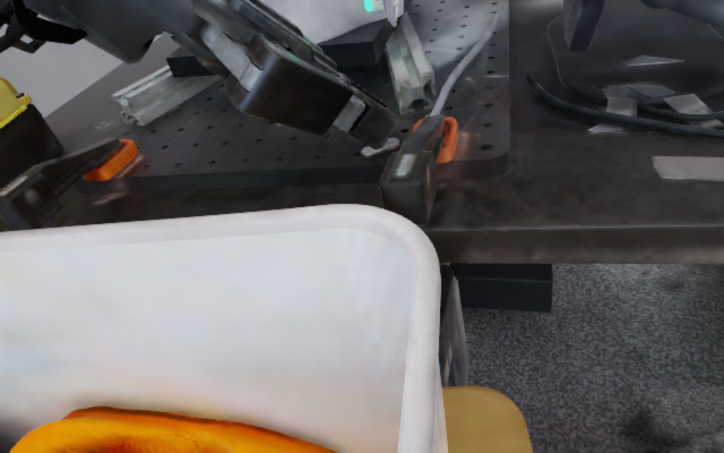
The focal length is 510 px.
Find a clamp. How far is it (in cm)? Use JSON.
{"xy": [36, 202], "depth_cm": 29.8}
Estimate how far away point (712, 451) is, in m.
0.85
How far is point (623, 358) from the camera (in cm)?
101.4
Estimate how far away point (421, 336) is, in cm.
9.4
